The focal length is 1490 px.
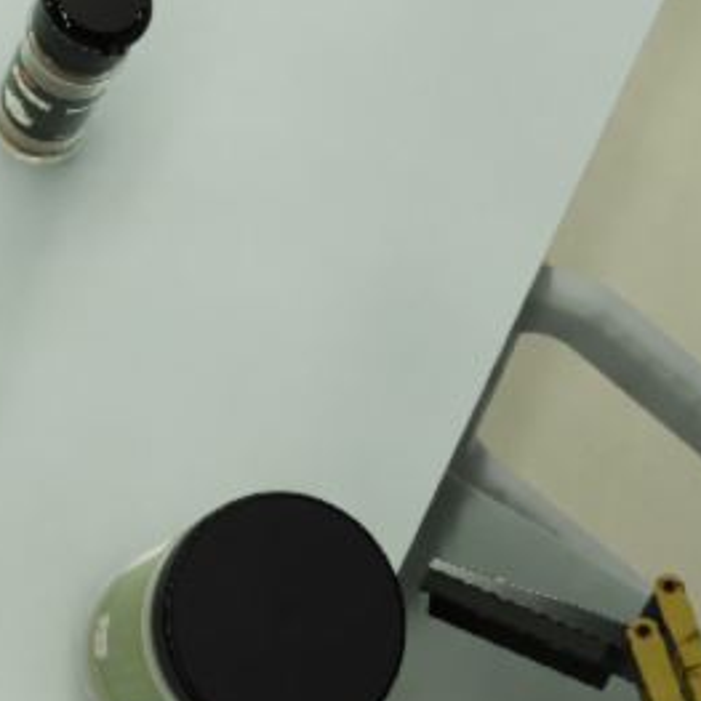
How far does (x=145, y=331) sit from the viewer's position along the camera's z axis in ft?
2.039

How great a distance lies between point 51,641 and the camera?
0.568 m

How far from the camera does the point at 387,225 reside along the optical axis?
0.685m

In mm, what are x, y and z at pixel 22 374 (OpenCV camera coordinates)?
(-132, 10, 594)

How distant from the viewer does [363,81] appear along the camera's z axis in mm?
702

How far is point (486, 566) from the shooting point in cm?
95.2

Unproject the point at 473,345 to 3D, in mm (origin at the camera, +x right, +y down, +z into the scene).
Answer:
(55, -2, 686)

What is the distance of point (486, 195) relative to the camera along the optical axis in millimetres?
712

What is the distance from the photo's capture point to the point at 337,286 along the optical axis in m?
0.665

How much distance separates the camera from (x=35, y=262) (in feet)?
2.002

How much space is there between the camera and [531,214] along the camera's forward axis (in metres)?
0.719

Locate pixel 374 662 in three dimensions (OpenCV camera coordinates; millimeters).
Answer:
(8, 103, 490)
